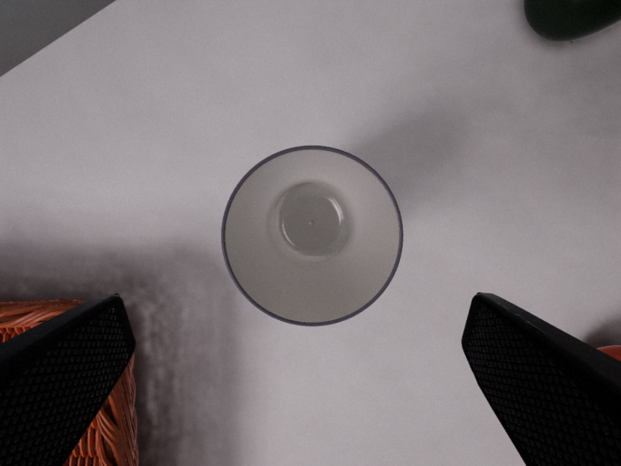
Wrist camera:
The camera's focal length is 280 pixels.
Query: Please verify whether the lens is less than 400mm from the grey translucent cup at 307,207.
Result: Yes
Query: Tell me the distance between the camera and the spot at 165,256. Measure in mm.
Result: 204mm
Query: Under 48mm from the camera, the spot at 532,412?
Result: No
